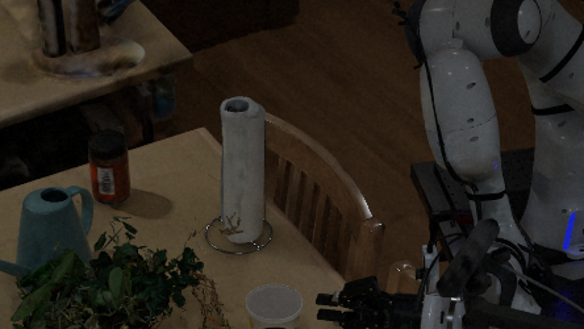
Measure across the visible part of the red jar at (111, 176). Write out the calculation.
Physical size ≈ 7.5 cm
Endpoints: (90, 178), (129, 175)
Size in pixels = √((129 - 90)² + (178 - 175)²) = 39 px
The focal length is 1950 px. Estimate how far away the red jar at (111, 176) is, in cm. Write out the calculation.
Distance = focal length · physical size / size in pixels = 1950 · 7.5 / 39 = 375.0 cm
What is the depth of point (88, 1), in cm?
467.4
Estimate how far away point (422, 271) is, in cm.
316.0
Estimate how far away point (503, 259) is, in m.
2.844
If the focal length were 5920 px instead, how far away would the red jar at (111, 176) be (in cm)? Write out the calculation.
Distance = focal length · physical size / size in pixels = 5920 · 7.5 / 39 = 1138.5 cm
